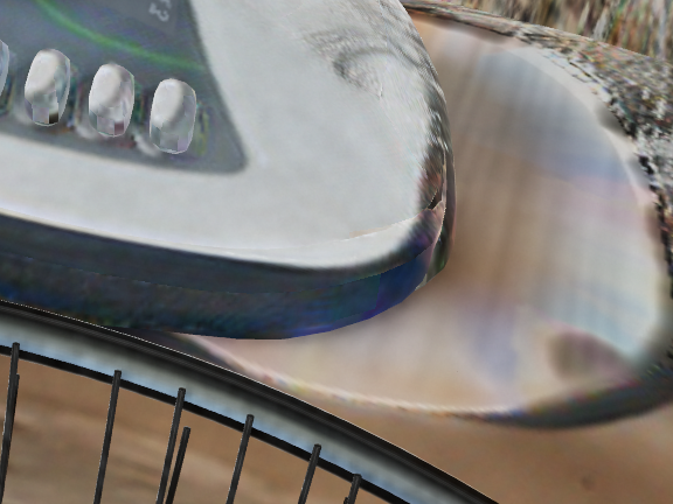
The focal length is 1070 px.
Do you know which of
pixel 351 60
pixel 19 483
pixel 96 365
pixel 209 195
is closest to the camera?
pixel 96 365

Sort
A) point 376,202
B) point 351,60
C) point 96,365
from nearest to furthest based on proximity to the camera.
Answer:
point 96,365, point 376,202, point 351,60

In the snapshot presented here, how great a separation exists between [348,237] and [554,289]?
0.086 meters

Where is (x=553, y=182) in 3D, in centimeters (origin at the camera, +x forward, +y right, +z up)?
(45.3, 9.2, 3.0)

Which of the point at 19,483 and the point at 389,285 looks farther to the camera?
the point at 389,285

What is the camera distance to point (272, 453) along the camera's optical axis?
0.312 metres

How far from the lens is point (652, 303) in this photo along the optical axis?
0.402 metres

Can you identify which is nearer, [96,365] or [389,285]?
[96,365]

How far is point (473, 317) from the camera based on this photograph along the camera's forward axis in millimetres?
363

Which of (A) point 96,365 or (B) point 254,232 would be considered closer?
(A) point 96,365

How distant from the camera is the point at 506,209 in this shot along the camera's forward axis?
0.426 m

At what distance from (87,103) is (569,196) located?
0.208 m

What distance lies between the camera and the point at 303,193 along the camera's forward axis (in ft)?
1.148

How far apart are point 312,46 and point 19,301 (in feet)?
0.470

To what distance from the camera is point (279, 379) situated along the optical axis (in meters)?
0.328

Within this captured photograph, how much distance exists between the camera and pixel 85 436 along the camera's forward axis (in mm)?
305

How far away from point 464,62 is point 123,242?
256mm

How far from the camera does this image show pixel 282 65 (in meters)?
0.375

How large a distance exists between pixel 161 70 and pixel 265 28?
0.049 m

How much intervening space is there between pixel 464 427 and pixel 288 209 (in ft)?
0.291

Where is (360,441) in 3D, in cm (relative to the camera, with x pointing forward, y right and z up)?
(17.2, 0.4, -3.0)

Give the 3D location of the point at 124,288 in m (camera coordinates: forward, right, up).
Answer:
(0.319, -0.063, -0.011)

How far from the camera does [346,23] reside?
0.420 metres
